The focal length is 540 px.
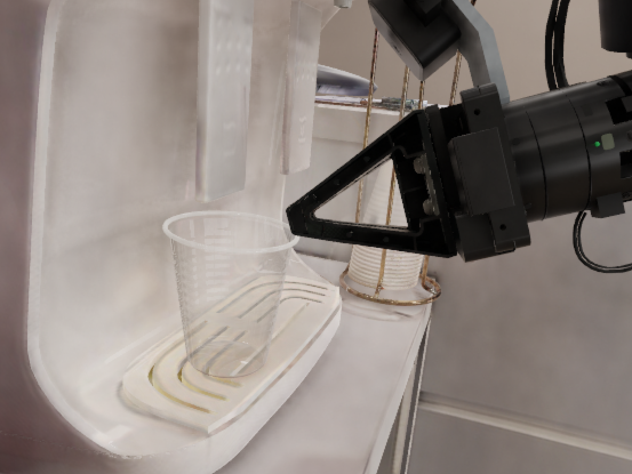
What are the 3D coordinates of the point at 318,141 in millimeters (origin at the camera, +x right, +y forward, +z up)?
(3, 581, 103)

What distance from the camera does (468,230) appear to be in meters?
0.211

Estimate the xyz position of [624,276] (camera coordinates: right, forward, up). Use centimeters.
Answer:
(29.7, 51.4, -3.8)

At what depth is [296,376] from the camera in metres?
0.332

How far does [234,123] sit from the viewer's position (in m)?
0.277

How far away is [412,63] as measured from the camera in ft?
0.862

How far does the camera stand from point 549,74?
0.278m

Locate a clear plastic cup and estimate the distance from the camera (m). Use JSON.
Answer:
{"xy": [244, 292], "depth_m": 0.267}

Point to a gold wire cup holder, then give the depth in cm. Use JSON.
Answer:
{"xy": [343, 275], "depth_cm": 54.5}

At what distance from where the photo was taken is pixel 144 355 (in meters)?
0.307

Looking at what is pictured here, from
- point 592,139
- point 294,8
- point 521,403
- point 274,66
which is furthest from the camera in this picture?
point 521,403

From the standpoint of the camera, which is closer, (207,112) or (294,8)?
(207,112)

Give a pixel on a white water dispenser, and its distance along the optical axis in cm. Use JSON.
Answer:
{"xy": [205, 396], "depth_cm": 27.4}

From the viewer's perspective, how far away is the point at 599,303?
52.7cm

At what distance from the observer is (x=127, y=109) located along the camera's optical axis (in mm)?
278

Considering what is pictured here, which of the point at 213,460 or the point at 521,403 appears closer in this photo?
the point at 213,460

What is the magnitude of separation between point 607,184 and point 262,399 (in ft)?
0.645

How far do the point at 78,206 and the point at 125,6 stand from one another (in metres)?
0.095

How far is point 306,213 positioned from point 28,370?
0.462ft

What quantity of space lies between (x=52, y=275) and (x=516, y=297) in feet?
1.455
